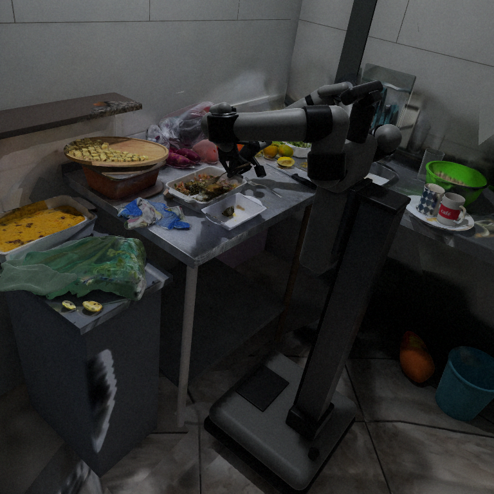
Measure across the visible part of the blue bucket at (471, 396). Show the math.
Actual span ≈ 35.6 cm
Edge pixels: (456, 419), (479, 350)
Apparent span = √((479 - 456)² + (419 - 350)²) = 73 px
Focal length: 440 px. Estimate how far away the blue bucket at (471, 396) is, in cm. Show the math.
Distance = focal length · actual span / apparent span = 440 · 35.6 / 73 = 214.6 cm
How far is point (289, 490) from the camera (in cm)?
162.7
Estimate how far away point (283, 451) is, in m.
1.651
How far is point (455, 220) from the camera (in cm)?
169.4
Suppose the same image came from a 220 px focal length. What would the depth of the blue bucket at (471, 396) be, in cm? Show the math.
Distance = focal length · actual span / apparent span = 220 · 35.6 / 73 = 107.3 cm
